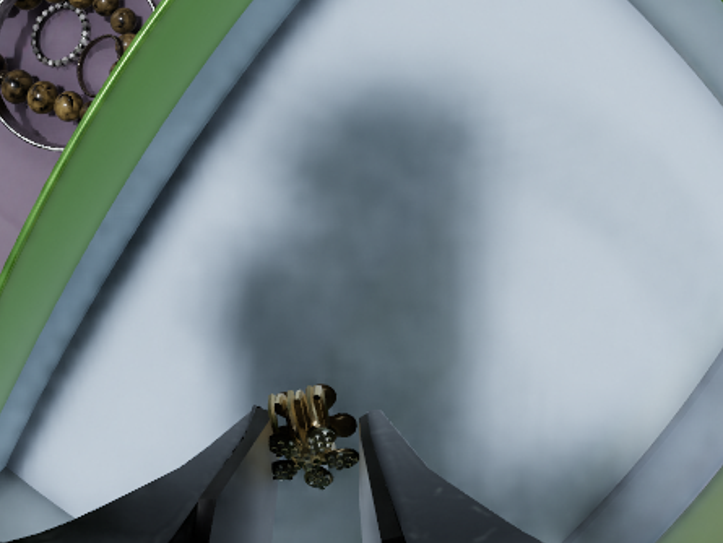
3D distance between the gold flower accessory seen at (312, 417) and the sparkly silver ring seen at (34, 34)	14.0 cm
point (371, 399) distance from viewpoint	16.2 cm
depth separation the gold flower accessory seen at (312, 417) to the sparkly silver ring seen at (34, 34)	3.0 cm
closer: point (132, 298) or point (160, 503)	point (160, 503)
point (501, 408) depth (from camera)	16.7 cm
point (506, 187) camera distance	15.1 cm
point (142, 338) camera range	15.2 cm
